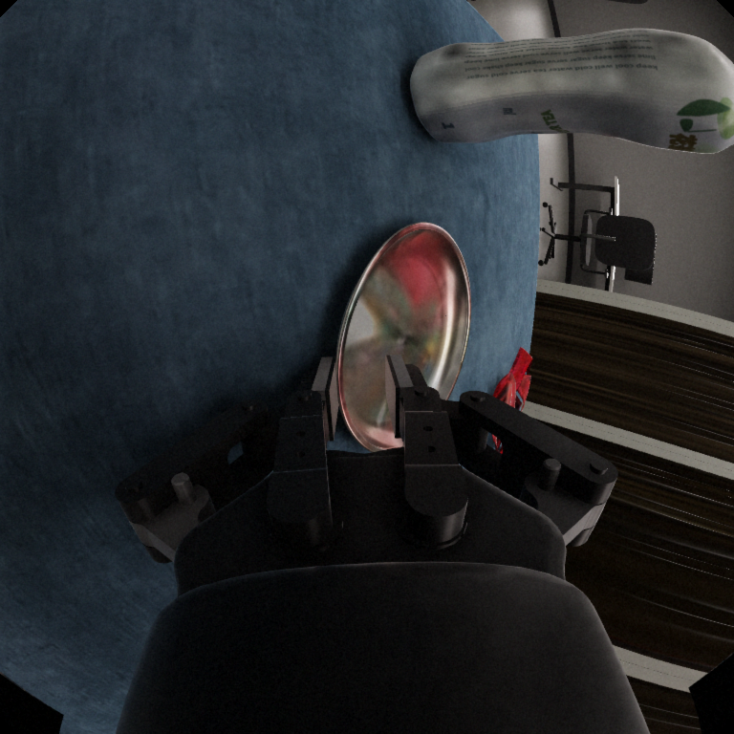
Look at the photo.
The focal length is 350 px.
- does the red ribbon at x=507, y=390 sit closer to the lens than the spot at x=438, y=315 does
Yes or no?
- No.
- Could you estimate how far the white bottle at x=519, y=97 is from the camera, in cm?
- The white bottle at x=519, y=97 has a depth from the camera of 12.3 cm.
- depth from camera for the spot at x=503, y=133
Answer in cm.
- The spot at x=503, y=133 lies at roughly 15.4 cm from the camera.
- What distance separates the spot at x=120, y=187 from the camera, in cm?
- The estimated depth of the spot at x=120, y=187 from the camera is 7.7 cm.
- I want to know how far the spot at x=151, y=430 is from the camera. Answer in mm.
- Along the camera's viewing axis, the spot at x=151, y=430 is 105 mm out.
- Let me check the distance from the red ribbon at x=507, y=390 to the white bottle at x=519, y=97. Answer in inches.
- The vector from the red ribbon at x=507, y=390 to the white bottle at x=519, y=97 has a length of 10.7 in.
